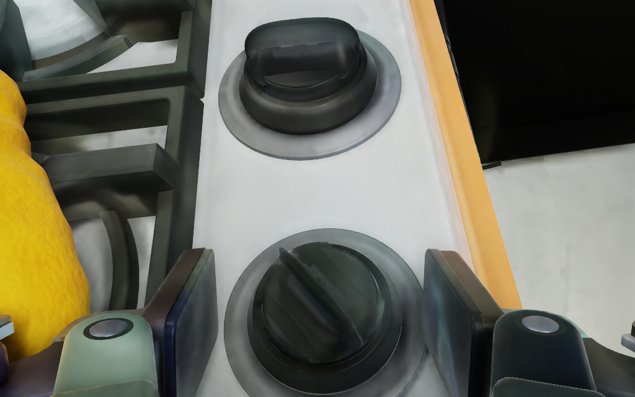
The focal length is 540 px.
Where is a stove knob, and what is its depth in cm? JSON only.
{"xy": [297, 312], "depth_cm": 12.0}
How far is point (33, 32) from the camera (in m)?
0.198
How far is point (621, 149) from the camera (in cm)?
84.5
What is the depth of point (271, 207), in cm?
15.3
